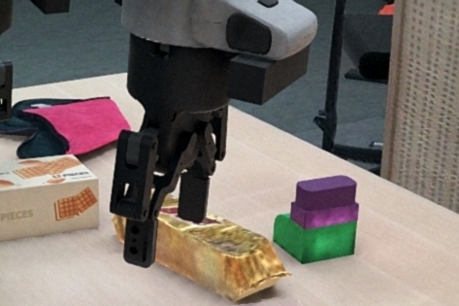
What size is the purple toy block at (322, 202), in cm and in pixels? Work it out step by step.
Real span: about 6.5 cm
Endpoints: (291, 207), (355, 197)
Apparent span = sqrt((355 - 291)^2 + (207 - 197)^2) = 65 px
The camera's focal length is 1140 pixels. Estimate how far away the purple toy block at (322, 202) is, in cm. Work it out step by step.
Depth = focal length * real span / apparent span = 1140 * 6.5 / 65 = 114.0 cm
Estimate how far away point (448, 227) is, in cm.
123.7
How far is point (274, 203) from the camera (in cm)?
127.7
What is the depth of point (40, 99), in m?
1.563
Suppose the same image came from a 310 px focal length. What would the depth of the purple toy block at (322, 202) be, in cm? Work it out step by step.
Depth = focal length * real span / apparent span = 310 * 6.5 / 65 = 31.0 cm
